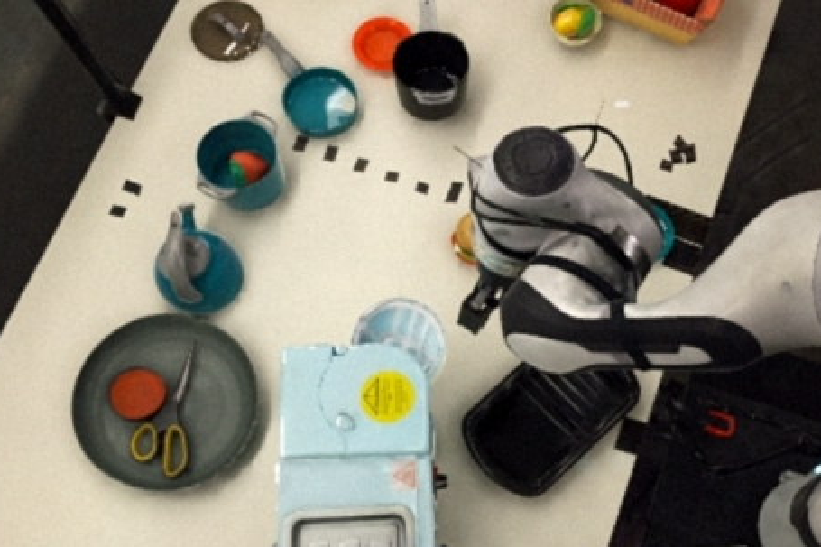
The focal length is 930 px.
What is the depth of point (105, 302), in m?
1.341
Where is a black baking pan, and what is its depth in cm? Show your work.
Location: (542, 423)
Opposite edges: (511, 371), (588, 452)
Apparent size = √((588 - 511)² + (452 - 371)²) = 112 px
Real size ≈ 15.5 cm
Depth = focal length × real size / apparent size = 930 × 15.5 / 112 = 128.7 cm
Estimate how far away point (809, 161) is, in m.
2.308
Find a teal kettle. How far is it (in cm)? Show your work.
Location: (183, 291)
Opposite edges: (160, 294), (223, 236)
Apparent size = √((223 - 160)² + (294 - 236)²) = 86 px
Real size ≈ 11.9 cm
Depth = focal length × real size / apparent size = 930 × 11.9 / 86 = 128.7 cm
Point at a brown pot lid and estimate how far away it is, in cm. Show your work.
Location: (210, 33)
Opposite edges: (191, 31), (262, 31)
Apparent size = 262 - 191 = 71 px
Real size ≈ 11.2 cm
Depth = focal length × real size / apparent size = 930 × 11.2 / 71 = 146.7 cm
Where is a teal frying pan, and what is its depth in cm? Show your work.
Location: (309, 101)
Opposite edges: (283, 89), (340, 70)
Apparent size = √((340 - 283)² + (89 - 70)²) = 60 px
Real size ≈ 9.3 cm
Depth = focal length × real size / apparent size = 930 × 9.3 / 60 = 144.2 cm
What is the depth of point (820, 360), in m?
2.169
